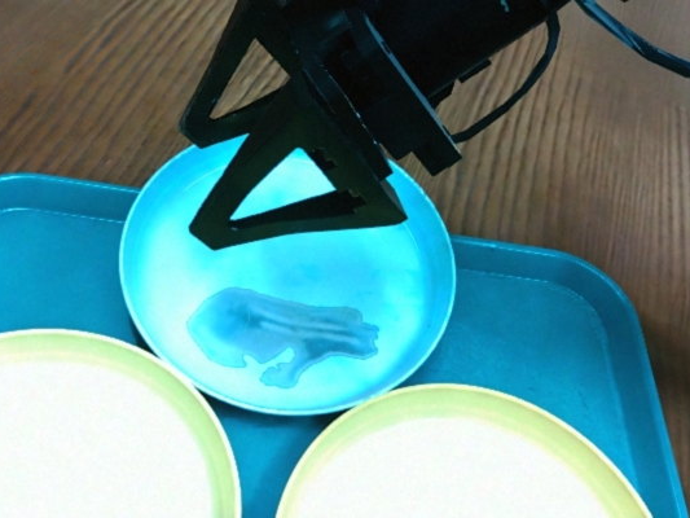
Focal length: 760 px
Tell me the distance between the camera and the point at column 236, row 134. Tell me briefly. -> Estimated at 13.9 inches.
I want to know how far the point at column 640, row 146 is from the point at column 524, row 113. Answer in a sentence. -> My estimate is 3.6 inches.
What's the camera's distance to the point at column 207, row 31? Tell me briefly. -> Close to 23.3 inches.
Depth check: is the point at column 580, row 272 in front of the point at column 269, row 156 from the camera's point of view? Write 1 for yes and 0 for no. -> 0
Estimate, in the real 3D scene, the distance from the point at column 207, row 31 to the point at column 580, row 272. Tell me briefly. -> 13.2 inches or so.
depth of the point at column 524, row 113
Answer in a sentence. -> It's 23.3 inches away.
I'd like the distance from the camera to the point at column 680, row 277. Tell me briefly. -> 19.9 inches from the camera.
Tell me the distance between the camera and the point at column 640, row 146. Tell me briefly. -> Around 23.2 inches.
